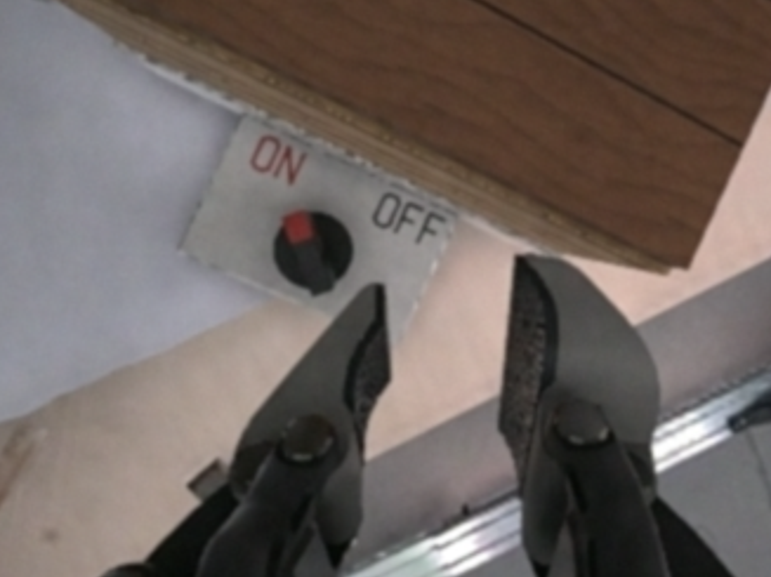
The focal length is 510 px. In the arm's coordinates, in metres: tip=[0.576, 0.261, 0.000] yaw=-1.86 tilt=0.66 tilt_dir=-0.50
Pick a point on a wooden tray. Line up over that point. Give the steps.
Wooden tray: pixel (251, 71)
Spot straight below the gripper: (418, 259)
Gap right in the picture ≈ -0.047 m
Gap up in the picture ≈ 0.052 m
Picture right, in the arm's axes = (cos(yaw), sin(yaw)) = (cos(-1.86), sin(-1.86)) = (-0.285, -0.958)
Picture up, in the arm's axes = (-sin(yaw), cos(yaw)) = (0.958, -0.285)
Move = gap right × picture right + gap up × picture up = -0.047 × (-0.285, -0.958) + 0.052 × (0.958, -0.285) = (0.063, 0.030) m
New position = tip + move = (0.576, 0.261) + (0.063, 0.030) = (0.639, 0.291) m
Length of the move = √(0.063² + 0.030²) = 0.070 m
Already lined up (within 0.02 m)? 0.070 ≥ 0.02, so no
